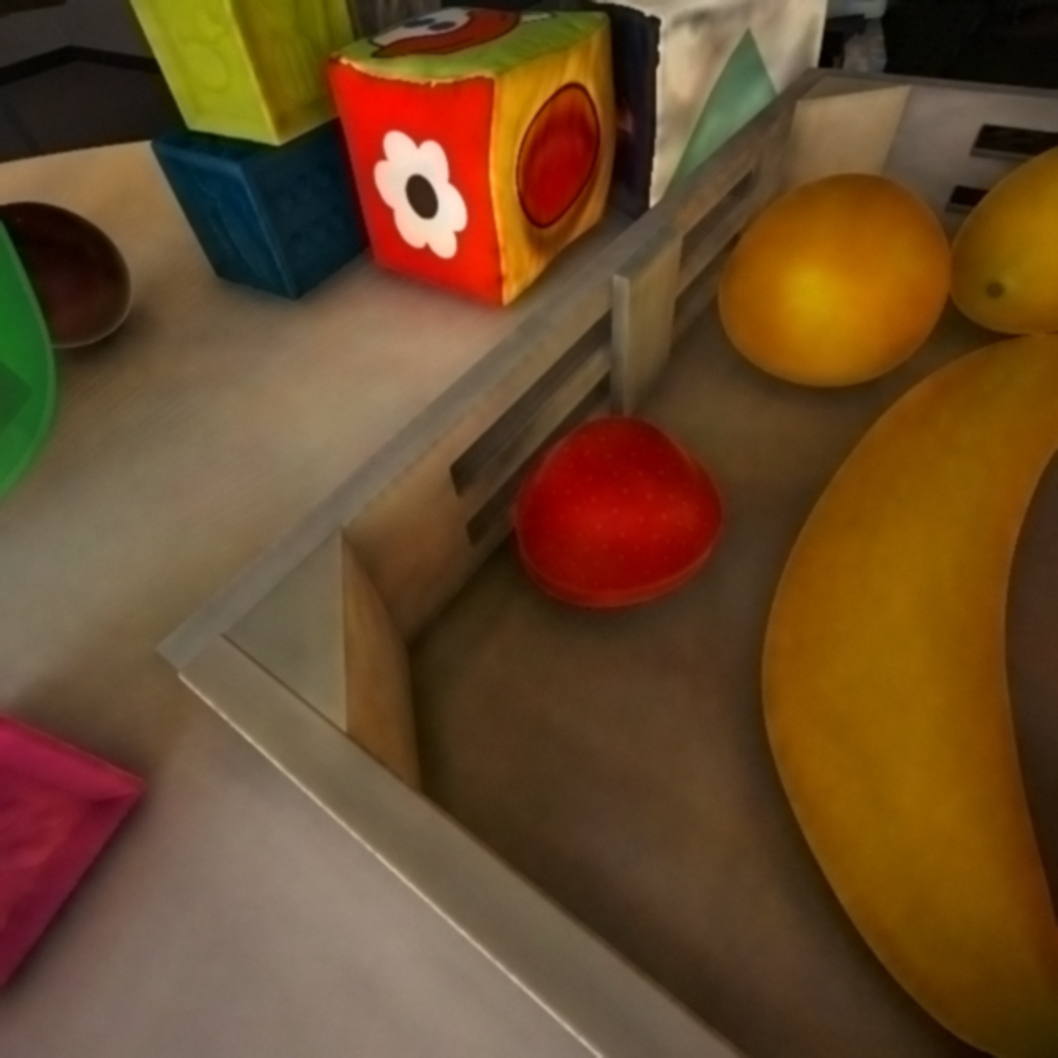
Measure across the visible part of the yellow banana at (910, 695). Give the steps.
Real size ≈ 11.6 cm
Opposite edges: (910, 390), (910, 995)
Apparent size = 995 - 390 = 605 px
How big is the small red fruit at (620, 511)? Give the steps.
Real size ≈ 4.4 cm
Opposite edges: (543, 588), (684, 448)
Apparent size = √((684 - 543)² + (588 - 448)²) = 199 px
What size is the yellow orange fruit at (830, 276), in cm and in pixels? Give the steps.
Real size ≈ 5.8 cm
Opposite edges: (764, 210), (909, 355)
Apparent size = √((909 - 764)² + (355 - 210)²) = 205 px
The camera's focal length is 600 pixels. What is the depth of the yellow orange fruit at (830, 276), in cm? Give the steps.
Depth = focal length · real size / apparent size = 600 · 5.8 / 205 = 17.0 cm
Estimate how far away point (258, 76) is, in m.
0.209
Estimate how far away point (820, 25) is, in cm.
23.4
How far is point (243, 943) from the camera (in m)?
0.117
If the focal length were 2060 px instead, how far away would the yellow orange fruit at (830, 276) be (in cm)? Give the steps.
Depth = focal length · real size / apparent size = 2060 · 5.8 / 205 = 58.3 cm
